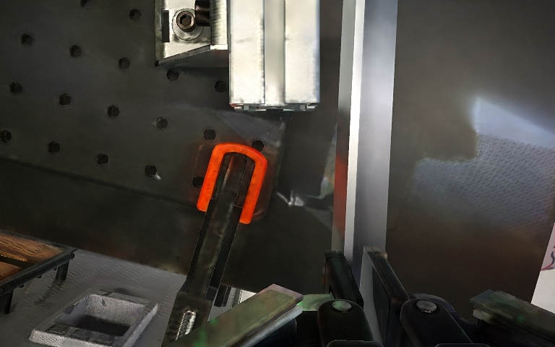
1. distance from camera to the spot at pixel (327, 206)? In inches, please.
about 10.2in
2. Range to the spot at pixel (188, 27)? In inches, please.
about 9.1in
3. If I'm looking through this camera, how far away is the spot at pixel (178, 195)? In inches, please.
about 9.7in
